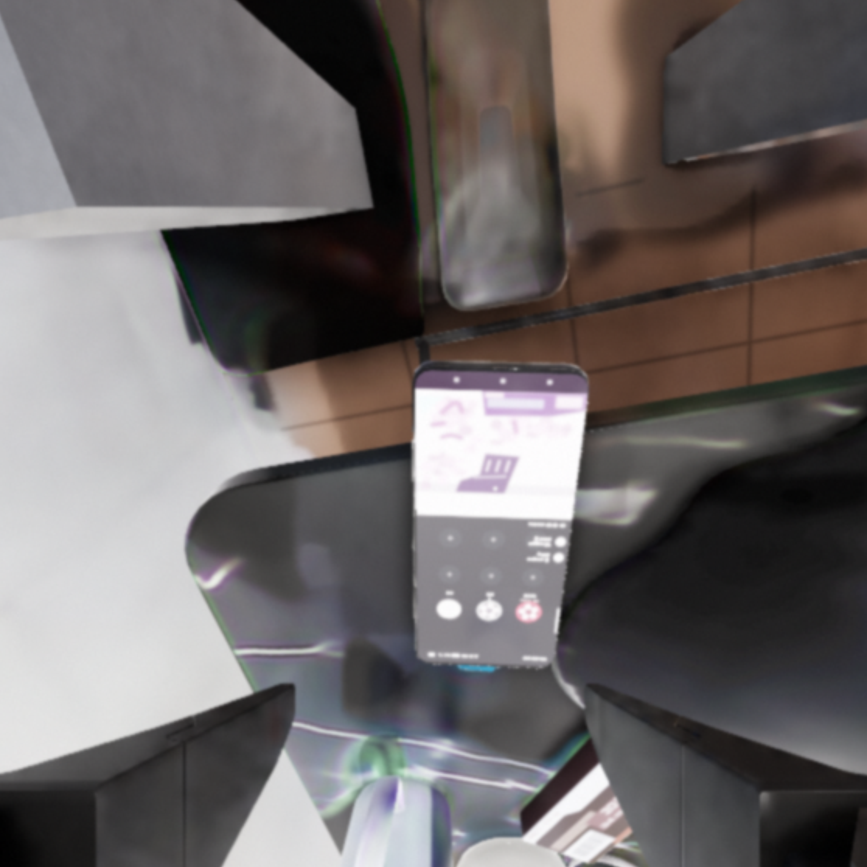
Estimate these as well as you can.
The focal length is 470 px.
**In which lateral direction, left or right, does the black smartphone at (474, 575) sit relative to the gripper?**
right

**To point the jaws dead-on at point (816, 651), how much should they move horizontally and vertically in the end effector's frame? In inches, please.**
7.0 inches to the right; 1.3 inches down

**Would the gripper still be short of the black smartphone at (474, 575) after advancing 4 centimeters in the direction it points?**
yes

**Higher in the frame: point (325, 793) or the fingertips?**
the fingertips

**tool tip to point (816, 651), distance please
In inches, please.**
7.9 inches

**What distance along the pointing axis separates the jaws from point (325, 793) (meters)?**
0.169 meters

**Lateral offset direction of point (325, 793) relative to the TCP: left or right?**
left

